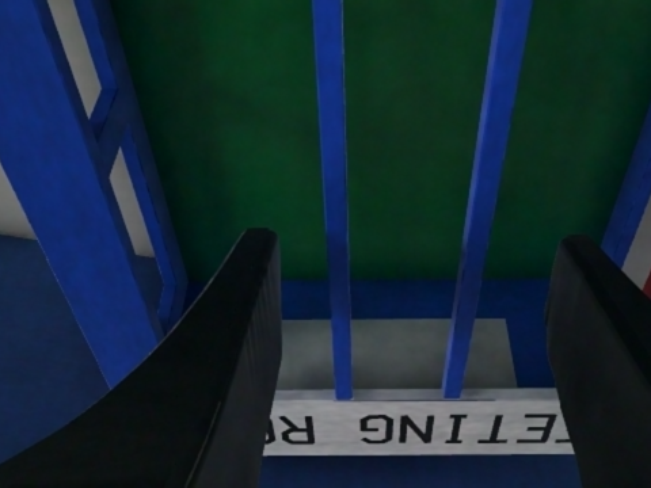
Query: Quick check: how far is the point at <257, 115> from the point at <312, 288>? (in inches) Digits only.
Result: 2.6
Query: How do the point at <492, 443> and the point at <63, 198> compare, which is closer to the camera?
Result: point at <63, 198>
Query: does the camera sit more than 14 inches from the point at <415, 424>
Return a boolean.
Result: false
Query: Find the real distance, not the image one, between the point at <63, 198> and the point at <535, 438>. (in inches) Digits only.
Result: 5.1
